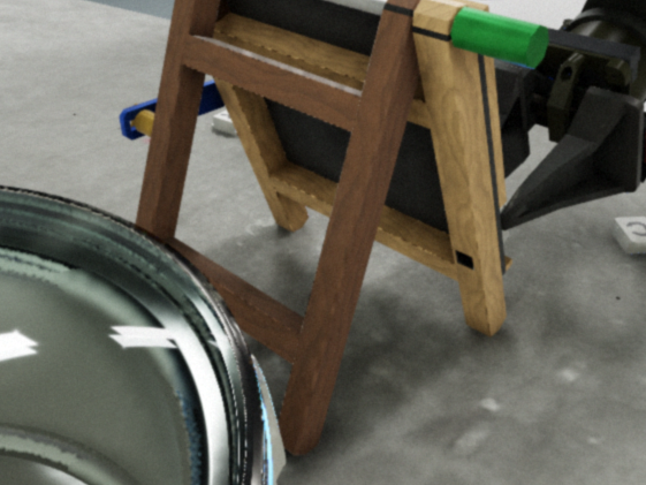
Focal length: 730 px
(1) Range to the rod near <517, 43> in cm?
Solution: I'd say 23.2 centimetres.
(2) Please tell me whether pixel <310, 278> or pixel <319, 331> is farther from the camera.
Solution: Looks like pixel <310, 278>.
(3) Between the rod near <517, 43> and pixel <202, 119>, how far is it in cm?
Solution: About 42.6 centimetres.
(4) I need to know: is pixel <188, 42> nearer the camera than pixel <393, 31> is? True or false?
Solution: False
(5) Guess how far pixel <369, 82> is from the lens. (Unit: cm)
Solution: Roughly 27.1 centimetres.
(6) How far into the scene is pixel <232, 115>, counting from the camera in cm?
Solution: The depth is 41.3 centimetres.
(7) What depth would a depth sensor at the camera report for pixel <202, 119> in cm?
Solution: 62.3 centimetres or so.
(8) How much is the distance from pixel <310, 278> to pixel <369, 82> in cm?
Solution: Estimated: 18.1 centimetres.
